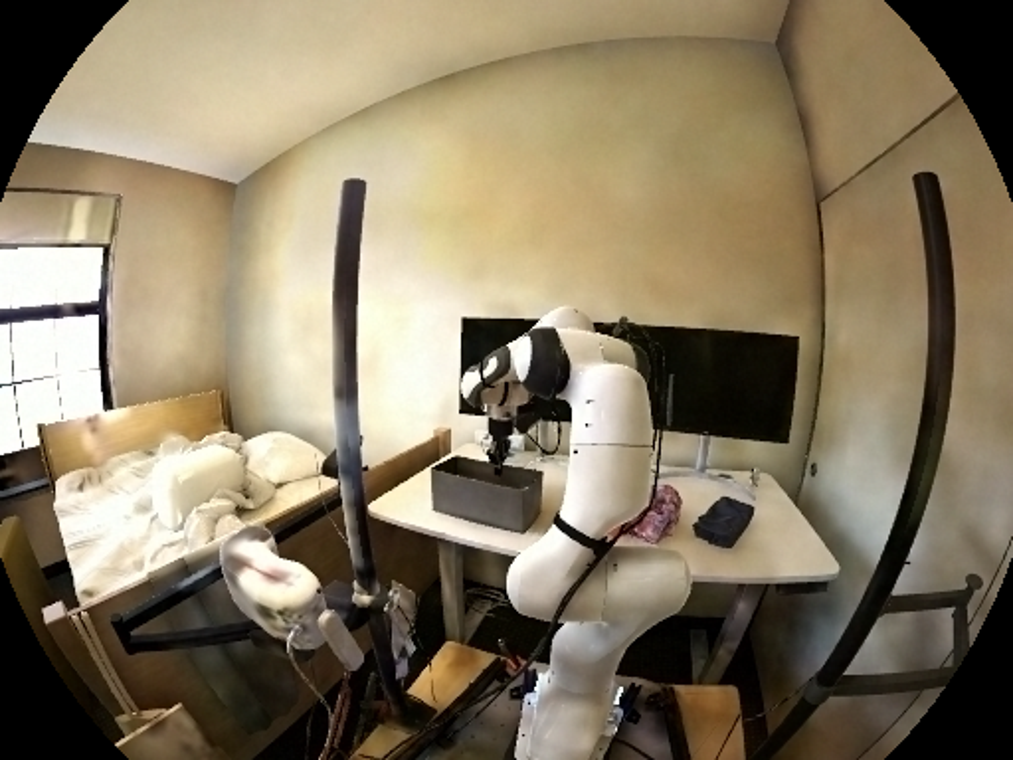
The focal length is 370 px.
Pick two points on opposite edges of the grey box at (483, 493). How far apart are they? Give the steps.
Actual size ≈ 31.2 cm
Edge pixels: (431, 483), (541, 504)
Size in pixels = √((541 − 431)² + (504 − 483)²) = 112 px
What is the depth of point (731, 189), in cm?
115.8
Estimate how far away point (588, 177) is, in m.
1.354
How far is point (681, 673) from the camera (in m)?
1.155
